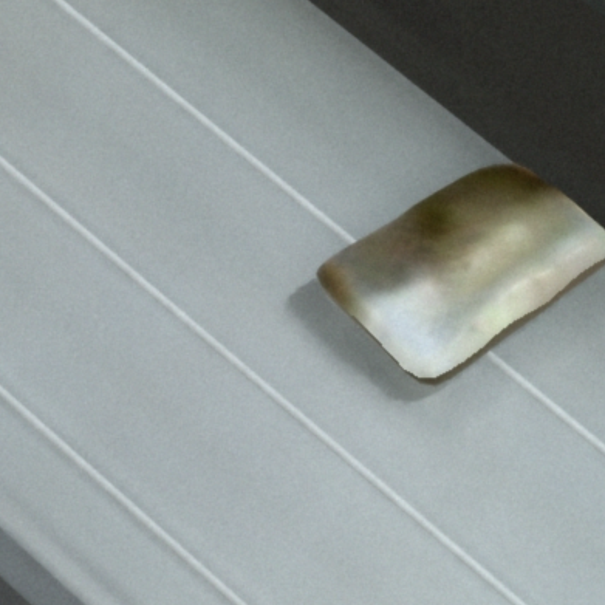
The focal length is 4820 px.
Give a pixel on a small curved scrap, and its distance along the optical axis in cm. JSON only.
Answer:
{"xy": [528, 232], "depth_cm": 57.5}

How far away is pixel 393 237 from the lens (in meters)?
0.575

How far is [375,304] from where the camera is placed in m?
0.570

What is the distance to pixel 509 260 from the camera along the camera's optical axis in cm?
57.3

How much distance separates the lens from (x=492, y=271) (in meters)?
0.572

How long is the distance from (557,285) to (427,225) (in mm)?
17

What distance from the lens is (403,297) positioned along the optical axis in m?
0.570

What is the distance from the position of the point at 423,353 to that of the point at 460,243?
1.6 centimetres

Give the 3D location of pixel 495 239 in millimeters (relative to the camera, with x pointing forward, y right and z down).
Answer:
(574, 23, -8)

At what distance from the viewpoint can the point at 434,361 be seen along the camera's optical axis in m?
0.566

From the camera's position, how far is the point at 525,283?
0.571 metres

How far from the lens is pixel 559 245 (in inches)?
22.59

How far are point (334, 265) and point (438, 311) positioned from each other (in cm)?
1.5

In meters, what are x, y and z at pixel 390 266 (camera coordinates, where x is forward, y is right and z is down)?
(0.574, 0.011, -0.004)
